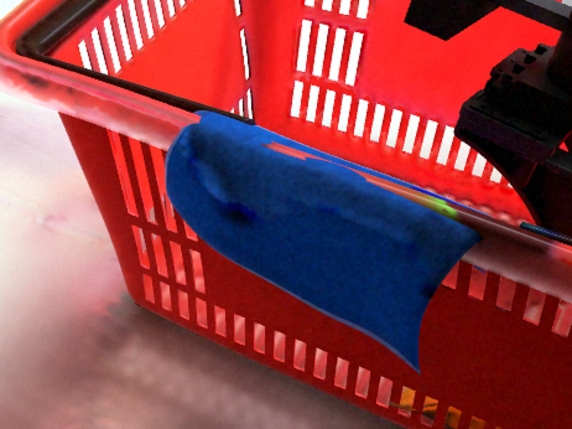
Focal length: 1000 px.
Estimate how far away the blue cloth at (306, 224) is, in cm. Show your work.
Physical size ~ 14.5 cm
Edges: (164, 158), (438, 286)
Size in pixels = sqrt((438 - 164)**2 + (286 - 158)**2) = 302 px
Depth = focal length * physical size / size in pixels = 1000 * 14.5 / 302 = 48.0 cm
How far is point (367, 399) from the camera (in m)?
0.643
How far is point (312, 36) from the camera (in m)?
0.801
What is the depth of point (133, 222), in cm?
63.9
